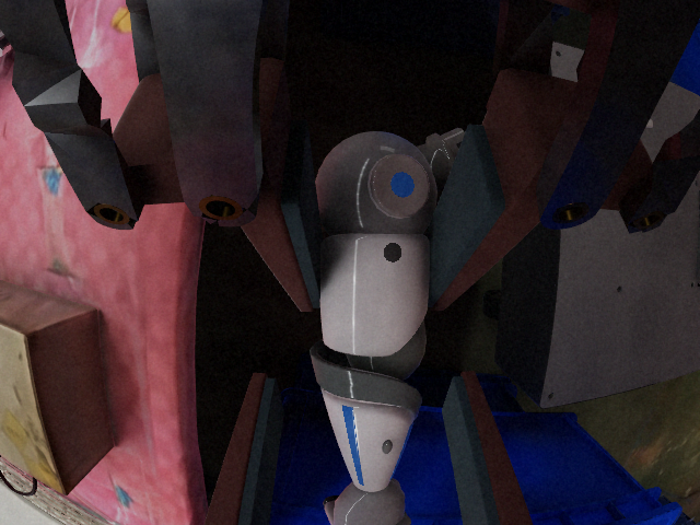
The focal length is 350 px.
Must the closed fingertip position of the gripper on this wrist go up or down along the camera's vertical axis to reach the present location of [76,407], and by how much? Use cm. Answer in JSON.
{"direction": "down", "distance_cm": 3.2}

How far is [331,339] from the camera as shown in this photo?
0.093 meters

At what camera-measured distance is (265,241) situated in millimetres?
64

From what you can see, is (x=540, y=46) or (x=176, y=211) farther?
(x=176, y=211)

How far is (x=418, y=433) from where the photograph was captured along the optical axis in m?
0.483

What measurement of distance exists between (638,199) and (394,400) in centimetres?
7.3

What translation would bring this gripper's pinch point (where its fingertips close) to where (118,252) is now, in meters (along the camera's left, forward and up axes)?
(0.119, 0.040, 0.046)

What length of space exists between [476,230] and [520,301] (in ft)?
1.819

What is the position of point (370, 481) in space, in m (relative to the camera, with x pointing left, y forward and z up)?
(-0.006, 0.097, -0.070)

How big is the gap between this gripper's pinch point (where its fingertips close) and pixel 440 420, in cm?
49.6

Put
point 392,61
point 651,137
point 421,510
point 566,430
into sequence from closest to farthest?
point 421,510, point 651,137, point 566,430, point 392,61

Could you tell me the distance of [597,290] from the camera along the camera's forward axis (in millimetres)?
432

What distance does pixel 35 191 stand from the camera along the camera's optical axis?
14.4 centimetres

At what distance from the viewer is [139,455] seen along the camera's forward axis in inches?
6.43

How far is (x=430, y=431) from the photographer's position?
0.492m

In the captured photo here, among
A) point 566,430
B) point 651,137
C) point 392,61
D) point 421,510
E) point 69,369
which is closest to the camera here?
point 69,369

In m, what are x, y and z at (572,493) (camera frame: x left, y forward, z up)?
(-0.298, 0.334, -0.309)

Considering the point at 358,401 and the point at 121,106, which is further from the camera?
the point at 121,106

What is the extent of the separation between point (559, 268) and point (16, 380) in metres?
0.548

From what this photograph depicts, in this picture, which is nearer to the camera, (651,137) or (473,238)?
(473,238)

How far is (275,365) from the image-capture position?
860 millimetres

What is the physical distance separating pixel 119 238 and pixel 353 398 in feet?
0.453

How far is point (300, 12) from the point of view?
753 millimetres

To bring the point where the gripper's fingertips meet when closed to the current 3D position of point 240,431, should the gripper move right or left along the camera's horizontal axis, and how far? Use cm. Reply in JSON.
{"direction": "left", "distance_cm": 3.4}

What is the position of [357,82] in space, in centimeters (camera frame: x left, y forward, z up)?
(-1.7, 77.9, 43.6)

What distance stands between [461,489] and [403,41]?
91.4 cm

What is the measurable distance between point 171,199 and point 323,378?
6.3cm
